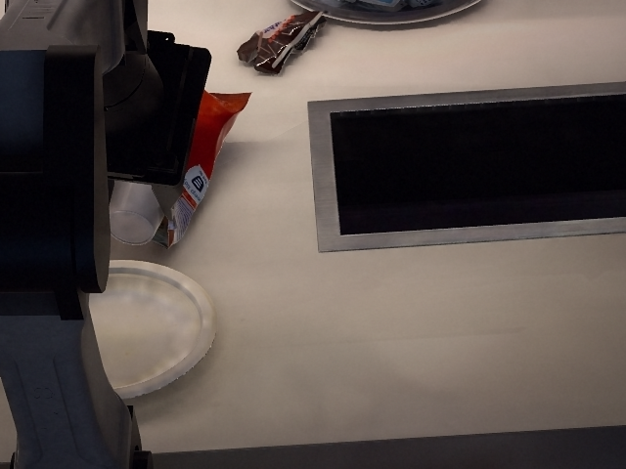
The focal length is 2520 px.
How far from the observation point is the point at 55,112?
1265mm

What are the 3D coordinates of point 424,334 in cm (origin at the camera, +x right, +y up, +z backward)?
(7.8, -7.0, -175.2)

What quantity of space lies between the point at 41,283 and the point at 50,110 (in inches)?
3.45

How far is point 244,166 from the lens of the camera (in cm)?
191.3

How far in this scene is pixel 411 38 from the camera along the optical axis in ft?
6.684

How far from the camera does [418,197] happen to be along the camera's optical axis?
94.32 inches

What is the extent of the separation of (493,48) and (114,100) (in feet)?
1.705

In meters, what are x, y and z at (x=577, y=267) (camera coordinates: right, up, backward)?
(0.189, -0.023, -1.802)

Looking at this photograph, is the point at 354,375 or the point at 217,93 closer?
the point at 354,375

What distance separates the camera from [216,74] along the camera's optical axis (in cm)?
201.0

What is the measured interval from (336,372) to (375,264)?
4.69 inches

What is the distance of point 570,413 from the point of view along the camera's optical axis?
5.522 feet

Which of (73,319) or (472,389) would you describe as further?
(472,389)

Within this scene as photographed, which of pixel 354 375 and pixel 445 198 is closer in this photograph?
pixel 354 375

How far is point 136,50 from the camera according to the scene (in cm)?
152.5

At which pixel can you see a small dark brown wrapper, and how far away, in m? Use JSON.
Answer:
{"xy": [266, 43], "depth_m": 2.015}

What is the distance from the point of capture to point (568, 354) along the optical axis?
5.675 feet

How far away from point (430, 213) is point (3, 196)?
41.20 inches
